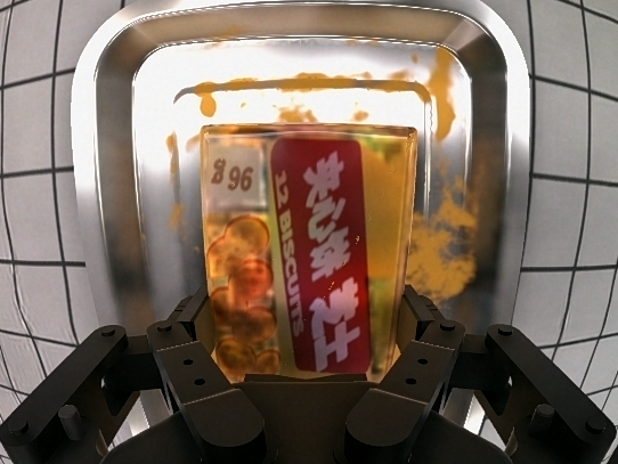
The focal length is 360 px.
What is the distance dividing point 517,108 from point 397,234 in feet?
0.237

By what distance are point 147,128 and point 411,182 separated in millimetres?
108

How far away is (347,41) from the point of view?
5.19 inches

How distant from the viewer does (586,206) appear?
15.0 centimetres

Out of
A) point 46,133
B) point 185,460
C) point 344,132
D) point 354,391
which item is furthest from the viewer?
point 46,133

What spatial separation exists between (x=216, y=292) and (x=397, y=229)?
0.071 metres

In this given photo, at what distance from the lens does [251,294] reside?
132 mm

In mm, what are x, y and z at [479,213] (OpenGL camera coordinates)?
(73, 8, -143)

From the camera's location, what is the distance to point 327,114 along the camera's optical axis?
5.45 inches

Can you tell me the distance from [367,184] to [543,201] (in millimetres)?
98

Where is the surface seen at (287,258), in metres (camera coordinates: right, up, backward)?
(-0.008, -0.009, -0.130)

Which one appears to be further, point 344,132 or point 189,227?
point 189,227

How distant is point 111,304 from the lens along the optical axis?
14.1 cm

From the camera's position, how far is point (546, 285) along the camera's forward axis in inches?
6.34

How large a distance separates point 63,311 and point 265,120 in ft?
0.470

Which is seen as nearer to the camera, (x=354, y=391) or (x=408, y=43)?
(x=354, y=391)

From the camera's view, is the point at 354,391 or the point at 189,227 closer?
the point at 354,391

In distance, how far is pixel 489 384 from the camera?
0.099 m

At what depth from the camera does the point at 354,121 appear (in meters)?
0.139

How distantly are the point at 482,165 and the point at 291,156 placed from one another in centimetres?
8.0

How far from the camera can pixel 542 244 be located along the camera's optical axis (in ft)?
0.513

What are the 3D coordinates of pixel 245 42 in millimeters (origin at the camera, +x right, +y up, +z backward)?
(-26, 76, -131)

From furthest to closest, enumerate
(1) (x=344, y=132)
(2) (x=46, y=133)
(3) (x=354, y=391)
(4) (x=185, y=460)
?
(2) (x=46, y=133) → (1) (x=344, y=132) → (3) (x=354, y=391) → (4) (x=185, y=460)
